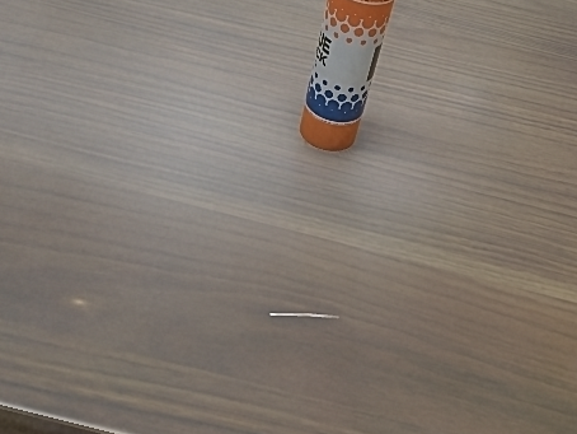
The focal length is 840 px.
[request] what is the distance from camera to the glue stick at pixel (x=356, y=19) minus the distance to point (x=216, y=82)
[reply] -7.4 cm.
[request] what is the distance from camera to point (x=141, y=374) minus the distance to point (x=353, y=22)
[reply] -5.5 cm.
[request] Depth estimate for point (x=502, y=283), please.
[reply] 34.5 cm.
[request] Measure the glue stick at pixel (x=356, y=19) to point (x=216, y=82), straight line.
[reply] 9.8 cm.
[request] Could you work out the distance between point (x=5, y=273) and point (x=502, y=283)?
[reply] 19.4 cm.
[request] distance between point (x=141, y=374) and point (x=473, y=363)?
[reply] 12.1 cm.
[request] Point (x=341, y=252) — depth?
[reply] 34.3 cm.
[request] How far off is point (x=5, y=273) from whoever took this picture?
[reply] 30.8 cm.
